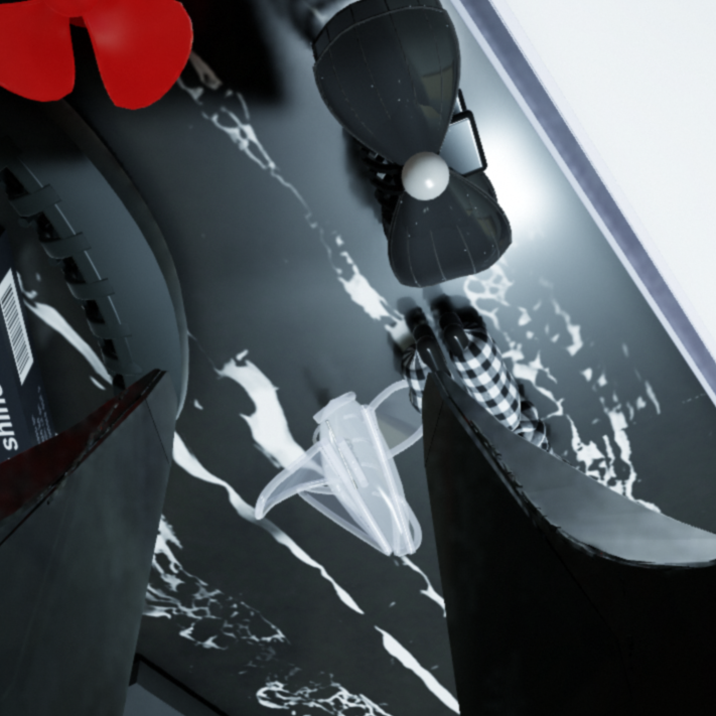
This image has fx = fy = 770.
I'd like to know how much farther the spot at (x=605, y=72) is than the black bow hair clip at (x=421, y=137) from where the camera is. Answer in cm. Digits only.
2.8

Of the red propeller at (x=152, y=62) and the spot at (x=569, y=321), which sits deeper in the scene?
spot at (x=569, y=321)

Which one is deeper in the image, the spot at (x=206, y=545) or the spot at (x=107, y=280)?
spot at (x=206, y=545)

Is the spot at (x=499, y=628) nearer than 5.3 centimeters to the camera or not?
No.

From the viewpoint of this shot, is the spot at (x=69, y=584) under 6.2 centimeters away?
No.

